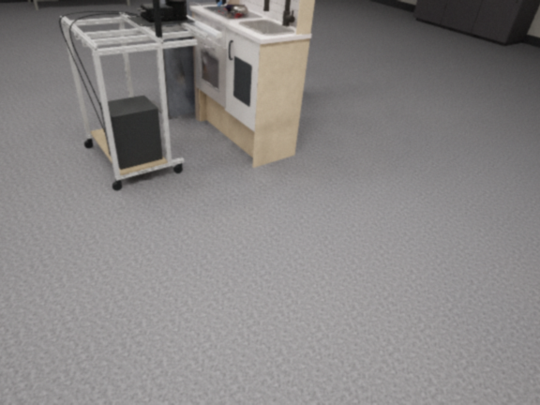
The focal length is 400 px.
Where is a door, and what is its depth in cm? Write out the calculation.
Position in the image: (236, 83)
Edge pixels: (241, 121), (242, 35)
Size in pixels = sqrt((242 - 241)^2 + (121 - 35)^2) = 86 px
Actual size ≈ 40.7 cm
Distance = focal length * actual size / size in pixels = 400 * 40.7 / 86 = 189.3 cm
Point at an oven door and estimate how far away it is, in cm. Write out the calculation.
Position in the image: (209, 79)
Edge pixels: (210, 39), (210, 97)
Size in pixels = 97 - 39 = 58 px
Actual size ≈ 30.6 cm
Distance = focal length * actual size / size in pixels = 400 * 30.6 / 58 = 211.0 cm
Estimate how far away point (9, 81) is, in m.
2.722
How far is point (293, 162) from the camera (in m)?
2.135
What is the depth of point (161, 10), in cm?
173.3
